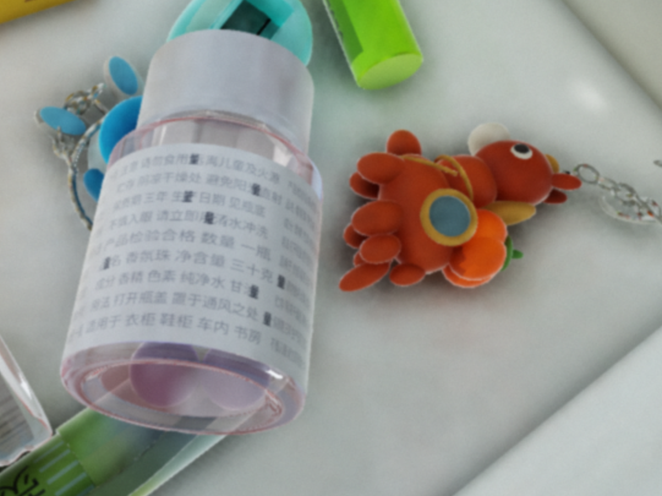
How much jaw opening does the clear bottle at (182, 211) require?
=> roughly 3.7 centimetres
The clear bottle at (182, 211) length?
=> roughly 5.5 centimetres
